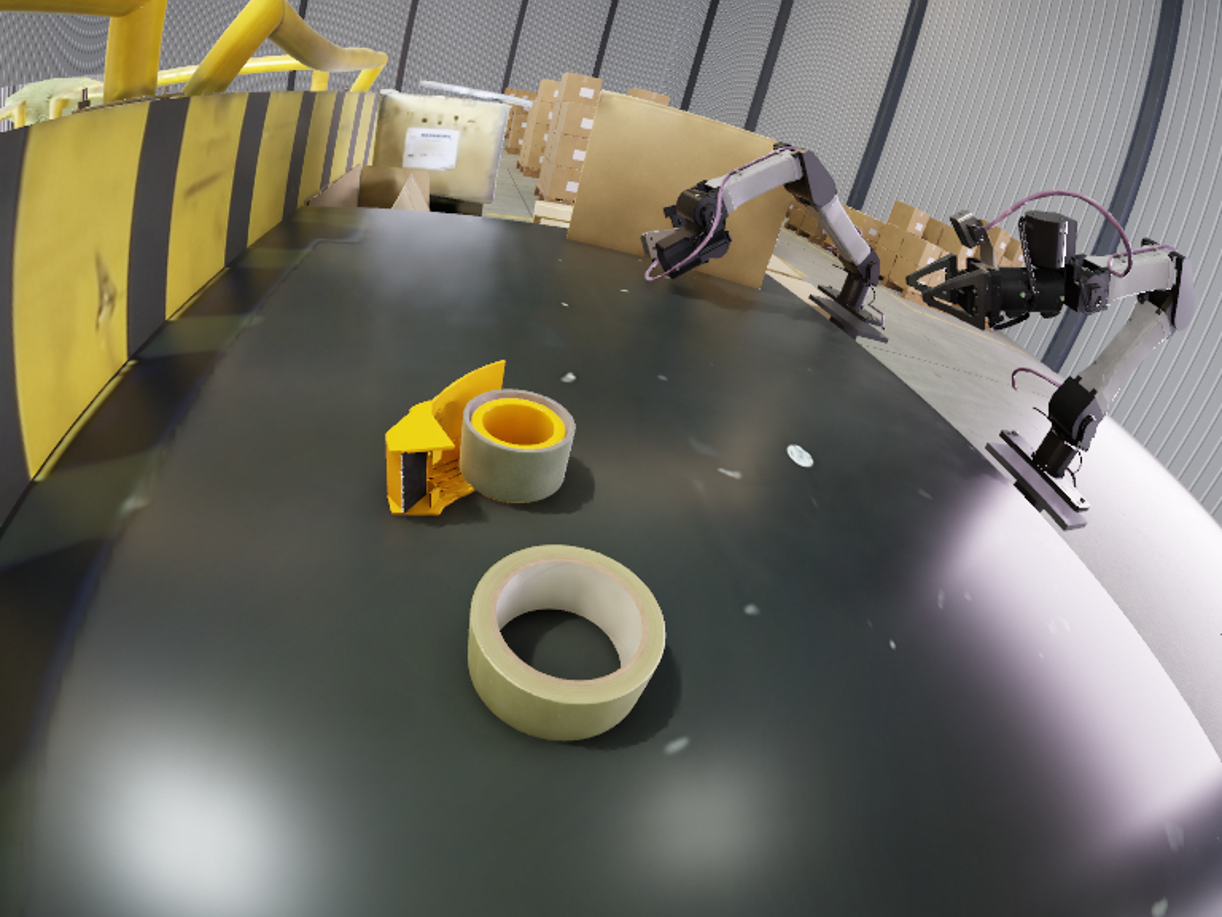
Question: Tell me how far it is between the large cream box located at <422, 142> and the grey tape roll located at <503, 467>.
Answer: 191.3 cm

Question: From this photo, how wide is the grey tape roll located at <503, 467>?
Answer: 7.9 cm

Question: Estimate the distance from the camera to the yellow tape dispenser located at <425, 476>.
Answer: 35.7 cm

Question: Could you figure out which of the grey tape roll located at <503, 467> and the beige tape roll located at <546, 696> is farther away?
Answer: The grey tape roll

